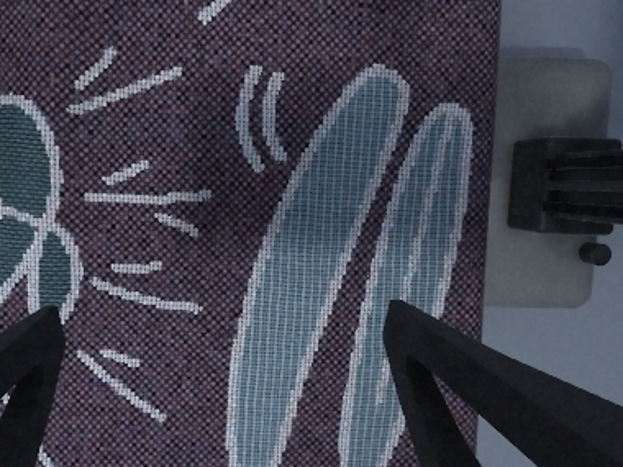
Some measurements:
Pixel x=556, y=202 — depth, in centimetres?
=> 74.7 cm.
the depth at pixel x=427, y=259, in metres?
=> 0.235 m.
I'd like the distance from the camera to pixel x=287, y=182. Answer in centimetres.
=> 21.4 cm.
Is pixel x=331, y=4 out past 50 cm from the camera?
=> No.
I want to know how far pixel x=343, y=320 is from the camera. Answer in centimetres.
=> 22.8 cm.
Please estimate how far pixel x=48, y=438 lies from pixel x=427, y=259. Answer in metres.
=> 0.215 m.
